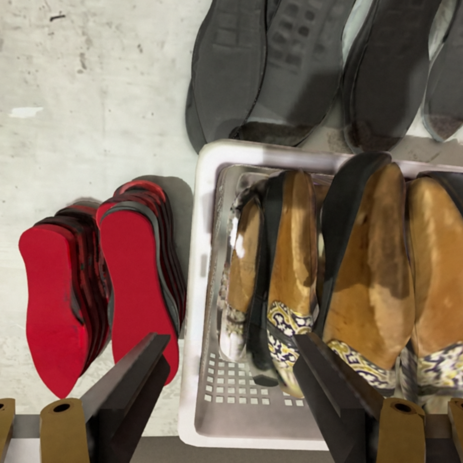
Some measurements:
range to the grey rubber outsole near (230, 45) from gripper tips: 0.301 m
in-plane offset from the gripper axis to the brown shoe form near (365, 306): Right: 0.084 m and up: 0.019 m
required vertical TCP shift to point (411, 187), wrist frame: Up: 0.097 m
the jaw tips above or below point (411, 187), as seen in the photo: Below
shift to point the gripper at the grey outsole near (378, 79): Right: 0.173 m and up: 0.248 m
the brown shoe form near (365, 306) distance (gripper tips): 0.088 m
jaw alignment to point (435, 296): Right: 0.126 m and up: 0.026 m
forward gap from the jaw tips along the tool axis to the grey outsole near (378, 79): 0.158 m
